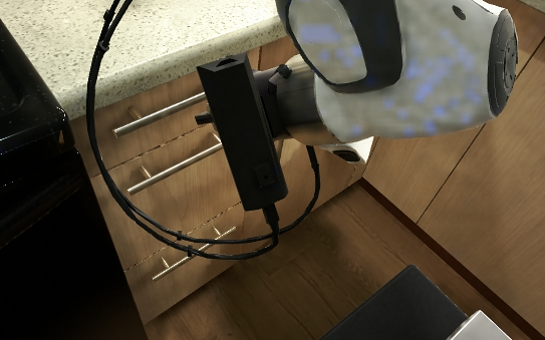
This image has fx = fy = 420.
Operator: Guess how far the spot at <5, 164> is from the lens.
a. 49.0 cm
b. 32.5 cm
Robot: b
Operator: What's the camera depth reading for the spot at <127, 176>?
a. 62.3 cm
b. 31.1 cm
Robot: a
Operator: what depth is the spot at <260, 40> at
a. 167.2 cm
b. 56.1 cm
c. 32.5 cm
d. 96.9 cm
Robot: b
